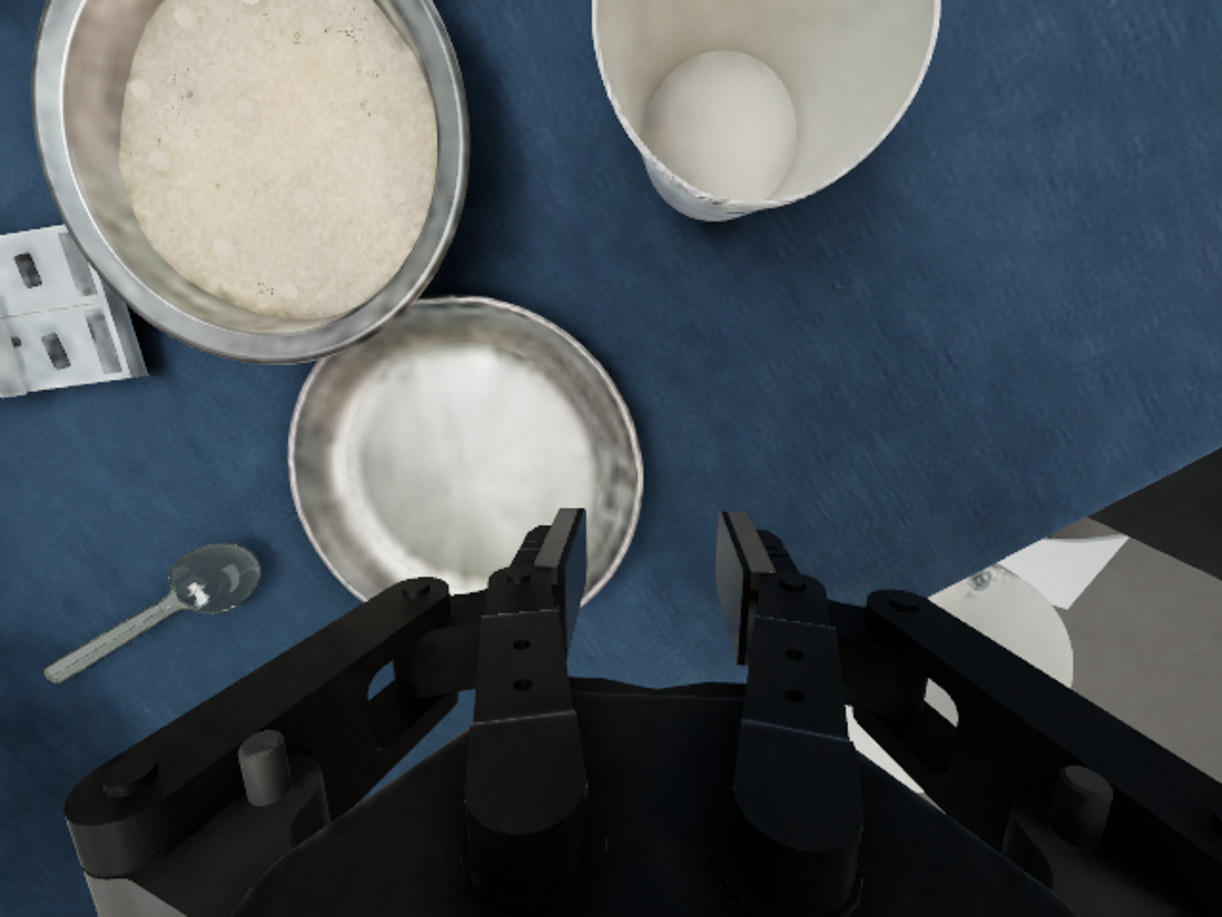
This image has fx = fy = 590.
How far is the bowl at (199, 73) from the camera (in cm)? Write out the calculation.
Real span ~ 13.4 cm
Edges: (45, 182), (467, 182)
Span in pixels = 467 - 45 = 422 px
Depth = focal length * real span / span in pixels = 590 * 13.4 / 422 = 18.7 cm
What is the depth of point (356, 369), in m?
0.228
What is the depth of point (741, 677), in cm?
25.6
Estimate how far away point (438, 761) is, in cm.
7.2
